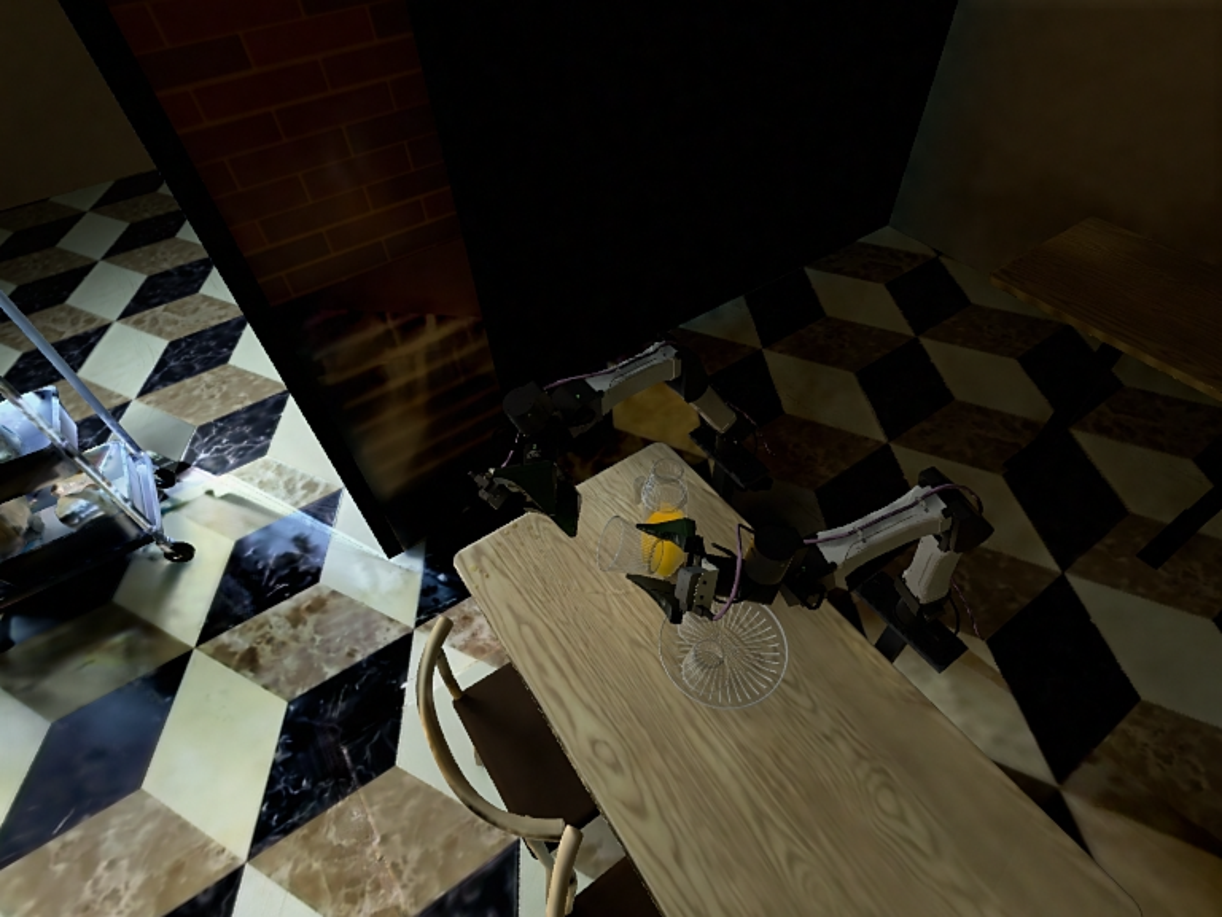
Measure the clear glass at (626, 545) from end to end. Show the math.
Actual size ≈ 10.0 cm
Edge pixels: (598, 541), (663, 551)
Apparent size = sqrt((663 - 598)^2 + (551 - 541)^2) = 66 px
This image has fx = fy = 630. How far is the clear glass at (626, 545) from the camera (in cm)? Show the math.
Depth = focal length * actual size / apparent size = 630 * 10.0 / 66 = 95.5 cm
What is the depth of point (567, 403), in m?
1.065
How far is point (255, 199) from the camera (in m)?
1.319
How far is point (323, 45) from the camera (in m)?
1.222
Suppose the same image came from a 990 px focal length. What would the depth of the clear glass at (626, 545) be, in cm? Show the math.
Depth = focal length * actual size / apparent size = 990 * 10.0 / 66 = 150.0 cm
